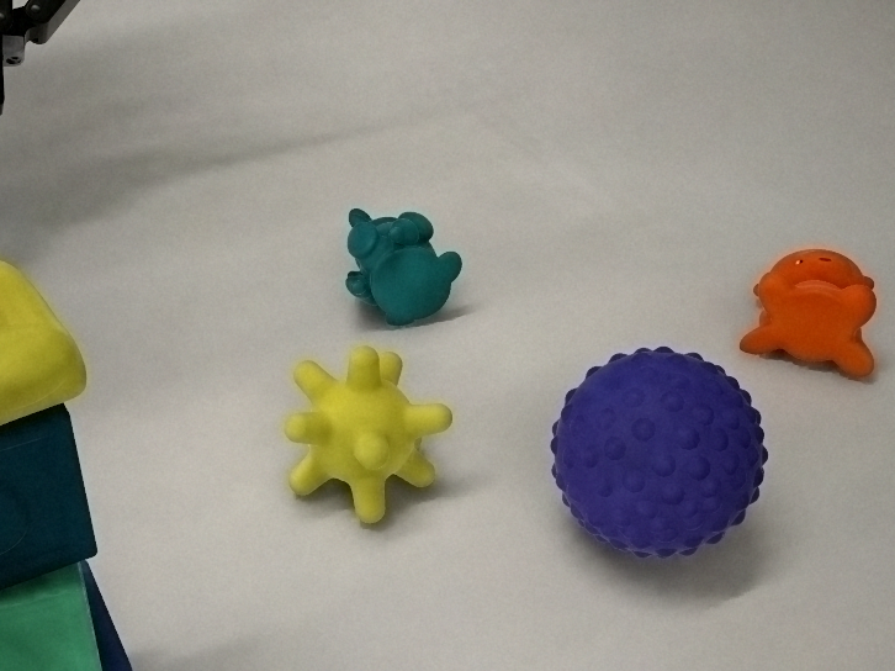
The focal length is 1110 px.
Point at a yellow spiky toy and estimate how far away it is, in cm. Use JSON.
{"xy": [374, 436], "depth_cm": 45.0}
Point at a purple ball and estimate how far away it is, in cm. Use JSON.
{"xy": [642, 448], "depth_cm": 41.4}
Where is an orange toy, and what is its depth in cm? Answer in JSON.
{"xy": [820, 327], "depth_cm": 55.6}
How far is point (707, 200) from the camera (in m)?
0.715
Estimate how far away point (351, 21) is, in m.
0.957
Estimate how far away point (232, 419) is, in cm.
53.1
